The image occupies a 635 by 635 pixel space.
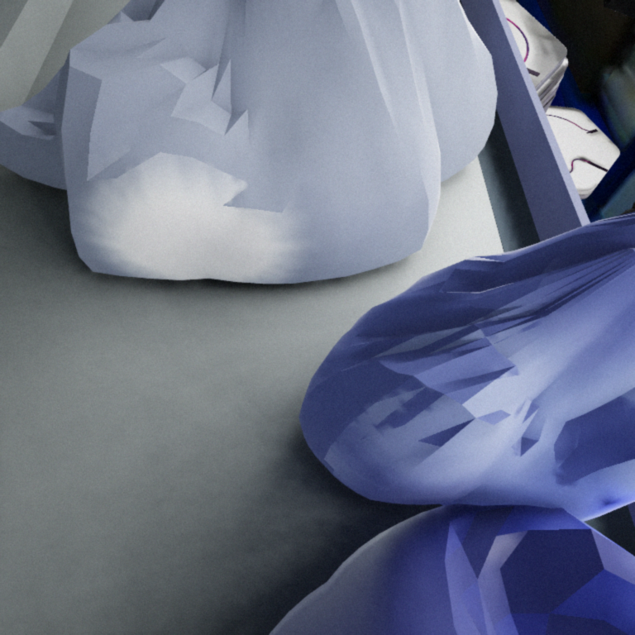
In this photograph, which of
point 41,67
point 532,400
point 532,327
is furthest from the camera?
point 41,67

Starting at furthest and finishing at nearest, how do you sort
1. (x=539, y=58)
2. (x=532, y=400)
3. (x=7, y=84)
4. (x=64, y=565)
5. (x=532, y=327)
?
(x=539, y=58)
(x=7, y=84)
(x=64, y=565)
(x=532, y=400)
(x=532, y=327)

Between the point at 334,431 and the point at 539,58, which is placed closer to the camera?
the point at 334,431

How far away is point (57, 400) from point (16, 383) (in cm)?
2.7

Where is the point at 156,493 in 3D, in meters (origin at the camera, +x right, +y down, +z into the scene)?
(-0.076, 0.083, 0.189)

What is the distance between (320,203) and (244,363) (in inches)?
3.65

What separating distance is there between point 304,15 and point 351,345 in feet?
0.477

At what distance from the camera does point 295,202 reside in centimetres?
19.4

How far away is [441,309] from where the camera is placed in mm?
98

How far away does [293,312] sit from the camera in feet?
0.759

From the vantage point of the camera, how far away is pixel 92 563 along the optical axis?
17.7 centimetres

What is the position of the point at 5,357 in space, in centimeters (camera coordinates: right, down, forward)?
(-17.2, 2.2, 22.1)

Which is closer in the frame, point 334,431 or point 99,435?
point 334,431

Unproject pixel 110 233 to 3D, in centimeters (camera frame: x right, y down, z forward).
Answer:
(-10.3, -4.2, 20.0)

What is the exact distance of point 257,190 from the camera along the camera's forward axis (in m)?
0.191

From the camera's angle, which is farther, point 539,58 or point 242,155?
point 539,58

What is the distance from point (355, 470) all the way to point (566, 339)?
81 millimetres

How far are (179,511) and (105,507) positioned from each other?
1.36 inches

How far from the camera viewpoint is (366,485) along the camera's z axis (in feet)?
0.483

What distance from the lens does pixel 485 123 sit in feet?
0.808

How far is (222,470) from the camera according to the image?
0.193 metres

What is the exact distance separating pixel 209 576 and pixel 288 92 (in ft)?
0.710

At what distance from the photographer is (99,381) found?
0.214 metres
